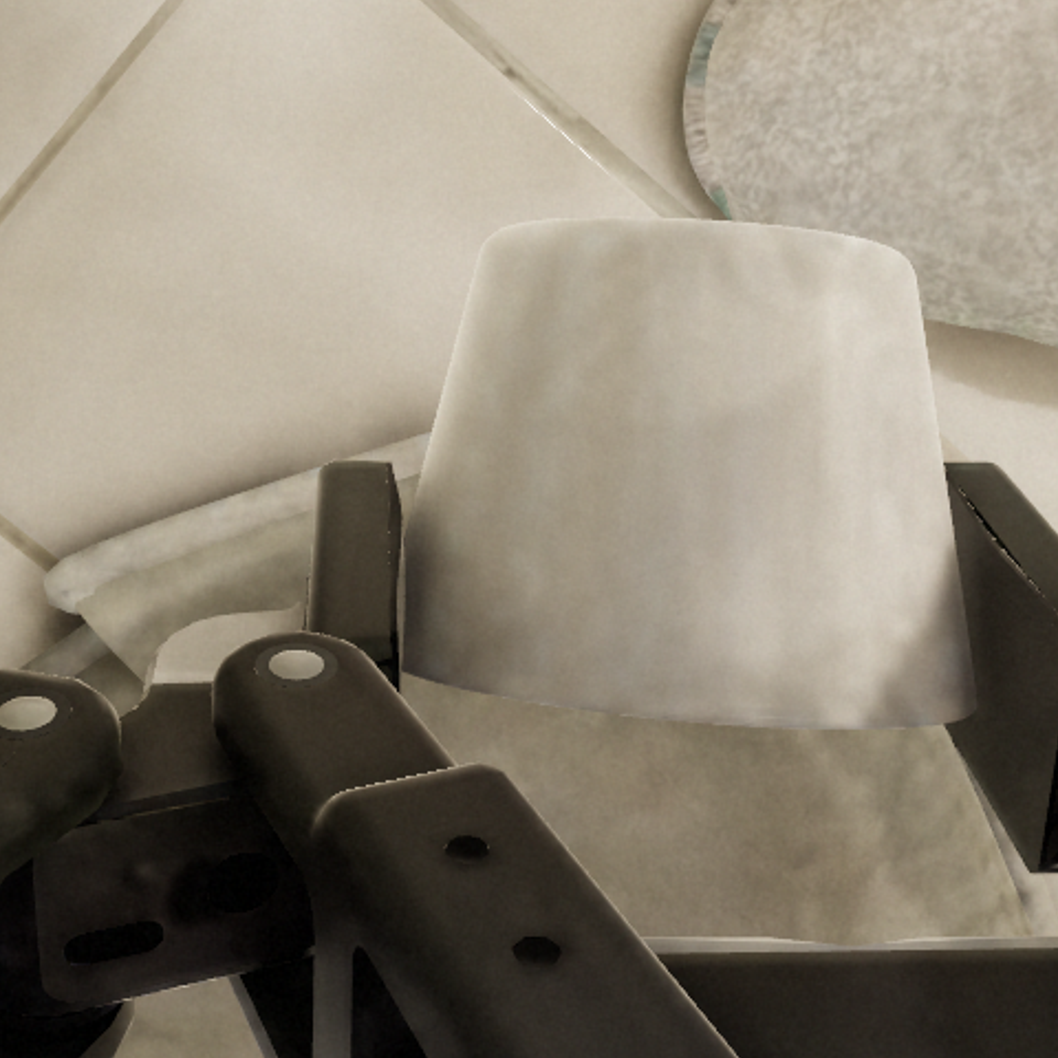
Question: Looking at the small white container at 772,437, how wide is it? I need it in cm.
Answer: 4.5cm

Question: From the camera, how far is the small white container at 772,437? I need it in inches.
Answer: 5.5in

